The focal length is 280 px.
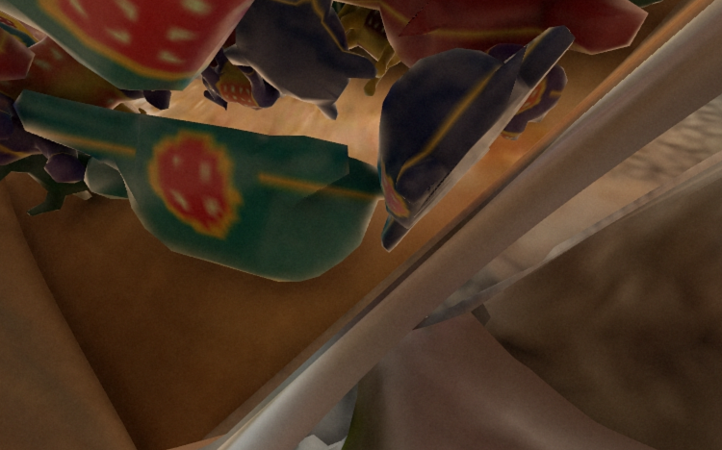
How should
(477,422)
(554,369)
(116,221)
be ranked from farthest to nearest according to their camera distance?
(116,221)
(554,369)
(477,422)

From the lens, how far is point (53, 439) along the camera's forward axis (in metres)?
0.018

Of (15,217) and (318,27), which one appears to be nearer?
(318,27)

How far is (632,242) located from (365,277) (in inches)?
1.88

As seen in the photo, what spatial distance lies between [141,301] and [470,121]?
3.49 inches

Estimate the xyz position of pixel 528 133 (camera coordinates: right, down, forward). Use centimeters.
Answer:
(5.2, -2.8, 8.7)

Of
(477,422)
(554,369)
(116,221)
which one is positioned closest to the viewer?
(477,422)

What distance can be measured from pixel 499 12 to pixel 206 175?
0.245 ft

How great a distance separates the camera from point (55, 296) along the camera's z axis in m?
0.079

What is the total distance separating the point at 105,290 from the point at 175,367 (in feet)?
0.119

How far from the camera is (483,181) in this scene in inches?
3.12

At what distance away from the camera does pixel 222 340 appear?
6.4cm

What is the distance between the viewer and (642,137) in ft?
0.046

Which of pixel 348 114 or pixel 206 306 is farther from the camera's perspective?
pixel 348 114

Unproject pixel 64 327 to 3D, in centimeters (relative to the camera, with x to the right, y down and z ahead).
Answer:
(-7.4, 2.6, 7.0)

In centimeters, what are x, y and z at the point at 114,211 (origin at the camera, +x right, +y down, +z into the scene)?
(-8.6, -0.5, 9.7)

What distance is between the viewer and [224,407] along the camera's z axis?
56 millimetres

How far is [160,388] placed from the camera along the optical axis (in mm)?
60

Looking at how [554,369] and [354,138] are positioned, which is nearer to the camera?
[554,369]

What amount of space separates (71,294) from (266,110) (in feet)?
0.296

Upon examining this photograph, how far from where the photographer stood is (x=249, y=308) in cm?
6.8

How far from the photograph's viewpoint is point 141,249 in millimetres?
85

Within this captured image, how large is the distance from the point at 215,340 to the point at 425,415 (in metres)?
0.053
